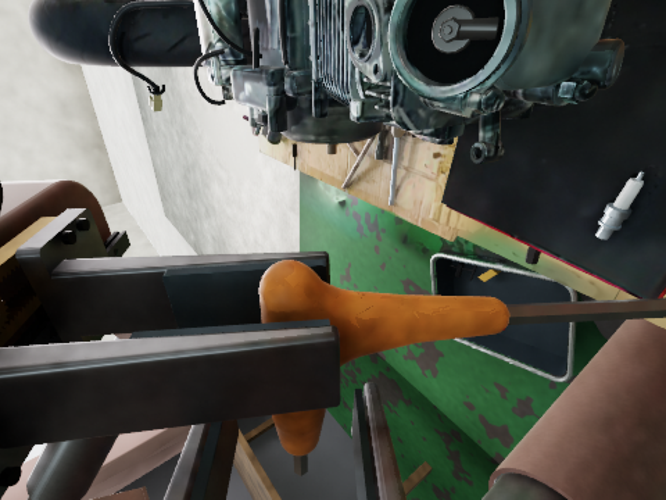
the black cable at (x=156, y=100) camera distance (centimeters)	49
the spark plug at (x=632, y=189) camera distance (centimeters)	31
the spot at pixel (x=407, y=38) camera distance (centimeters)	18
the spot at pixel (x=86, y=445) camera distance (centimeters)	38
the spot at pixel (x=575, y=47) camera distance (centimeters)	18
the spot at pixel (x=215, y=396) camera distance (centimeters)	8
